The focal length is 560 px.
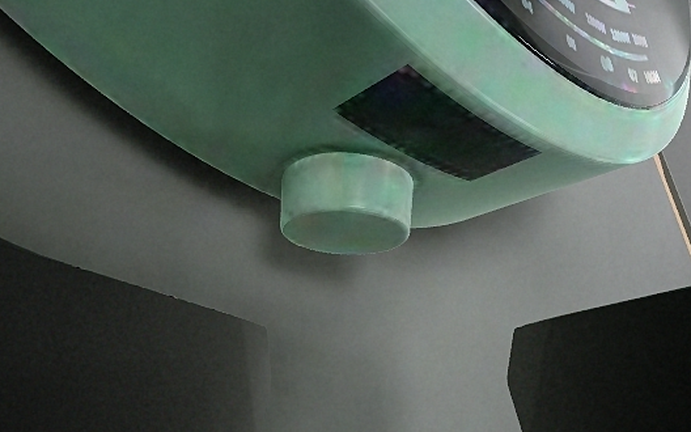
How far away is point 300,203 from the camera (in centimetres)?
10.1

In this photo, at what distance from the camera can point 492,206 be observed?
0.456ft

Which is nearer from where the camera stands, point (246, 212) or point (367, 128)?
point (367, 128)

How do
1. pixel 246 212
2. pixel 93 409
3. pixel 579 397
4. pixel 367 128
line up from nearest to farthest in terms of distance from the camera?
pixel 93 409 → pixel 579 397 → pixel 367 128 → pixel 246 212

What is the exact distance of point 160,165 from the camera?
0.119 metres

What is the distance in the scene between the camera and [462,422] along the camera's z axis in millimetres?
163

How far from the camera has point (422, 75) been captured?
8.0cm

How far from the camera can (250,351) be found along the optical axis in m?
0.079

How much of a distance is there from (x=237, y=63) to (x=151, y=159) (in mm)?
42

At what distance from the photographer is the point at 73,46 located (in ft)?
0.304

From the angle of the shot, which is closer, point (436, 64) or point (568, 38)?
point (436, 64)

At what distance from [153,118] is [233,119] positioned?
1.6 cm

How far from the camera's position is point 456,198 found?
123mm

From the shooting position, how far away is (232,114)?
9.6 cm

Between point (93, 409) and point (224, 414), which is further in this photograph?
point (224, 414)

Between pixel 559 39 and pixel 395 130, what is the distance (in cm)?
3.4

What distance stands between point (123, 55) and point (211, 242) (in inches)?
1.79

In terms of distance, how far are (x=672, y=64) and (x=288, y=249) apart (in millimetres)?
114

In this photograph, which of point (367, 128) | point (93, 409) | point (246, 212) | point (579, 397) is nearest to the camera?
point (93, 409)

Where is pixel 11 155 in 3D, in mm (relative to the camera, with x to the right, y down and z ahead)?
(-59, -11, 101)

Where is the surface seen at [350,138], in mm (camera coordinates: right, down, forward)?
(1, -13, 97)

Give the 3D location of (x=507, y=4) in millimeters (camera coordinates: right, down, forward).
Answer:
(25, -33, 85)

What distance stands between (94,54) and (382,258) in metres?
0.091
